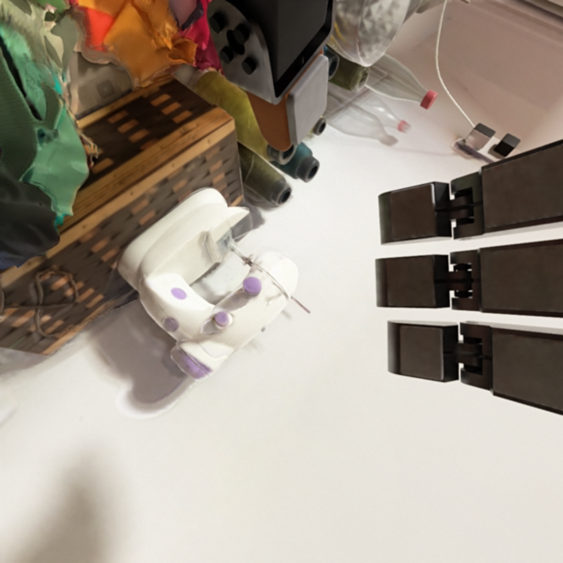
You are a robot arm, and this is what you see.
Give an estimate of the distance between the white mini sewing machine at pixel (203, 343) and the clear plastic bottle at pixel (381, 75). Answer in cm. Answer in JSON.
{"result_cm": 63.4}
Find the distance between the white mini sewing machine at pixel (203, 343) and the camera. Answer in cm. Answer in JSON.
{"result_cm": 33.1}
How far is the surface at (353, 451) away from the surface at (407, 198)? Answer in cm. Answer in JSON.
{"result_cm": 37.5}
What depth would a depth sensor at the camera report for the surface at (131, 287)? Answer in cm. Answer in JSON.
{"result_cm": 43.6}
